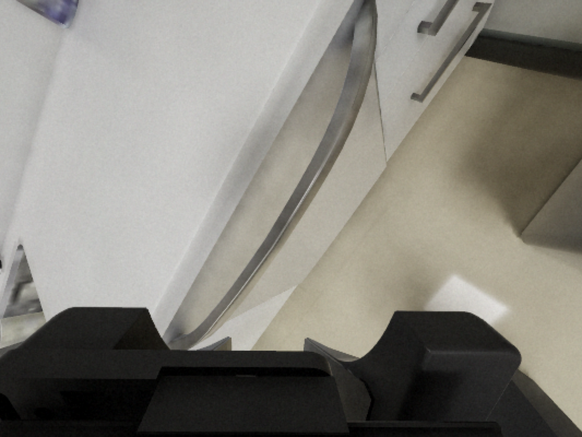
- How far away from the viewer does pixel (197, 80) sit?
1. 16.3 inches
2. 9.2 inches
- 2
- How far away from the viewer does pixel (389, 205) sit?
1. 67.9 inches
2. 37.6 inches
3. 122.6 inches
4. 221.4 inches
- 2
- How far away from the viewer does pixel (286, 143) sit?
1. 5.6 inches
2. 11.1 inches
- 2
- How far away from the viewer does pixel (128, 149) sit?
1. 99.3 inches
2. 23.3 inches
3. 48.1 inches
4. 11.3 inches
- 4
